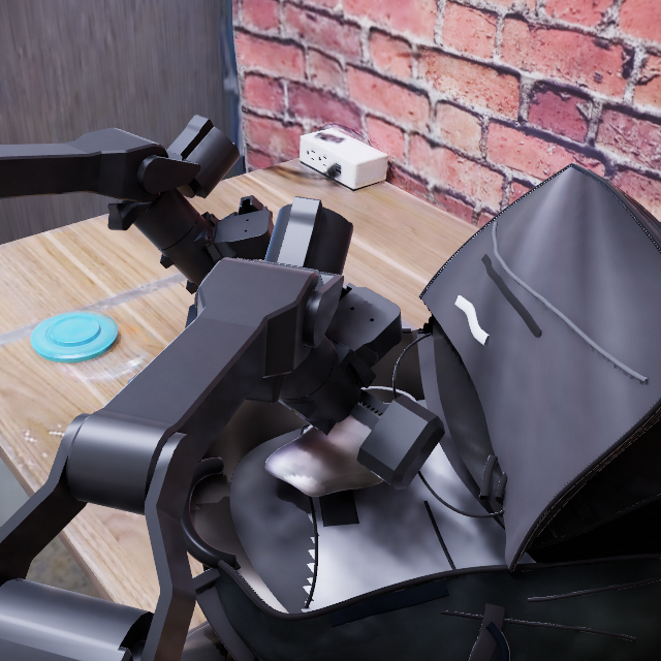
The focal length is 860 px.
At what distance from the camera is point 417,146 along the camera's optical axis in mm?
1306

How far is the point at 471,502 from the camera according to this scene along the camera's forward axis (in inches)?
28.96

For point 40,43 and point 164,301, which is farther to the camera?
point 40,43

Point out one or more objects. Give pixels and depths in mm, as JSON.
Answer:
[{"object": "white power strip", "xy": [333, 157], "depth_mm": 1356}]

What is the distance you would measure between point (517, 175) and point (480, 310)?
50.7cm

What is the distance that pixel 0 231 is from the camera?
243.9cm

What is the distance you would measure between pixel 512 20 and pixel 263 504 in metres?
0.684

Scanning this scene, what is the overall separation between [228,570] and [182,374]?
275 millimetres

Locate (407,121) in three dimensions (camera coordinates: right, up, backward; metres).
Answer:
(0.117, 0.317, -1.298)

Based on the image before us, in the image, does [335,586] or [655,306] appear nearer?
[655,306]

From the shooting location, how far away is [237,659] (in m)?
0.600

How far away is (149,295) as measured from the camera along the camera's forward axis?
42.50 inches

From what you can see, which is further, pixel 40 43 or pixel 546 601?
pixel 40 43

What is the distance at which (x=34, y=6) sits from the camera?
222.3cm

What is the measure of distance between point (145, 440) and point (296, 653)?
0.944 feet

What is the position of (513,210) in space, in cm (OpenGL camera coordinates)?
(15.7, 10.3, -73.1)

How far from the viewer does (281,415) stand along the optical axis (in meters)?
0.819

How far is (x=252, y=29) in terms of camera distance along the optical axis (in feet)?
4.826
